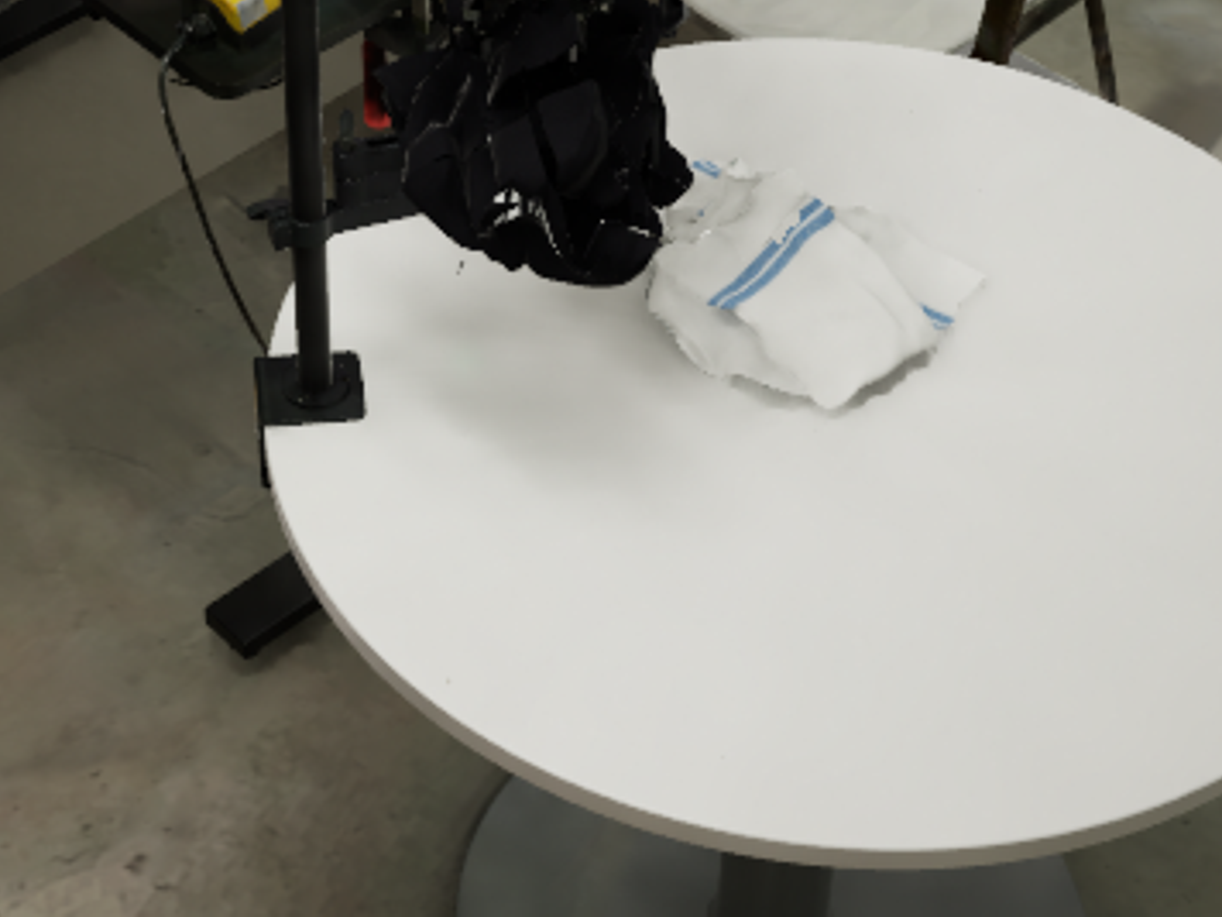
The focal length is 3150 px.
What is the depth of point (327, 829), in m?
3.05
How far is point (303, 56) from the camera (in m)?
2.29
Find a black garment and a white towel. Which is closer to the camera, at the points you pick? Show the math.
Black garment: at (557, 197), depth ≈ 225.5 cm
White towel: at (873, 283), depth ≈ 253.1 cm
Compare the depths: 225.5 < 253.1
Closer: black garment
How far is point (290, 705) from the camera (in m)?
3.17
